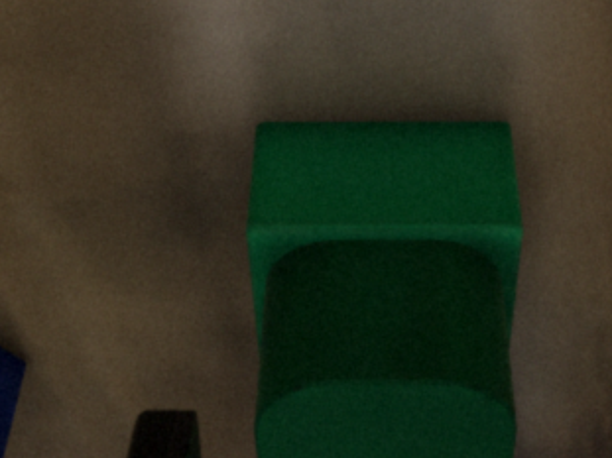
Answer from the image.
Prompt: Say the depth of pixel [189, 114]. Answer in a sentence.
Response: In camera coordinates, pixel [189, 114] has a depth of 15.4cm.

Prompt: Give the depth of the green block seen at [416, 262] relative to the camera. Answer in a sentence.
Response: The distance between the lens and the green block seen at [416, 262] is 13.7cm.

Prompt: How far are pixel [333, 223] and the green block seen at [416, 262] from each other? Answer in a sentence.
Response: Between pixel [333, 223] and the green block seen at [416, 262], the distance is 1.0cm.

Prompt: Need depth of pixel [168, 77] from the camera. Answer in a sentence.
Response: Pixel [168, 77] has a depth from the camera of 15.0cm.

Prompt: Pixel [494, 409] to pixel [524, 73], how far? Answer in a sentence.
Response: The direct distance between pixel [494, 409] and pixel [524, 73] works out to 4.2cm.

